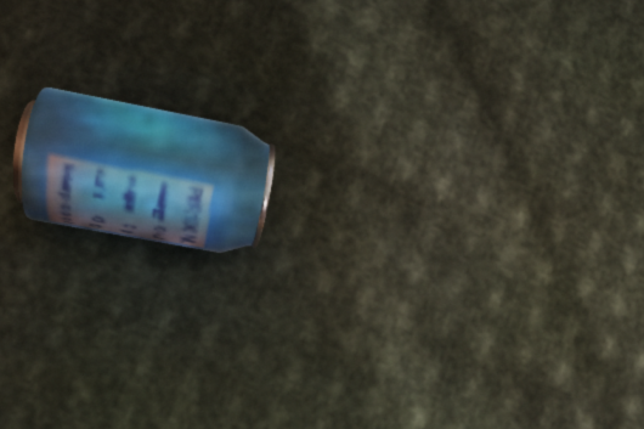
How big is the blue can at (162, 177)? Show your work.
Physical span ≈ 12.1 cm
Endpoints: (14, 148), (269, 199)
Apparent span = sqrt((269 - 14)^2 + (199 - 148)^2) = 260 px
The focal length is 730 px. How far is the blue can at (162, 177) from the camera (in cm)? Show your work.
Distance = focal length * physical span / apparent span = 730 * 12.1 / 260 = 34.0 cm
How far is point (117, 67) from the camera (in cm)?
41.1
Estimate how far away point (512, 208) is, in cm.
44.0
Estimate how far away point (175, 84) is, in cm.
41.5
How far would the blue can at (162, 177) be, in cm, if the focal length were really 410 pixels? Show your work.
Distance = focal length * physical span / apparent span = 410 * 12.1 / 260 = 19.1 cm
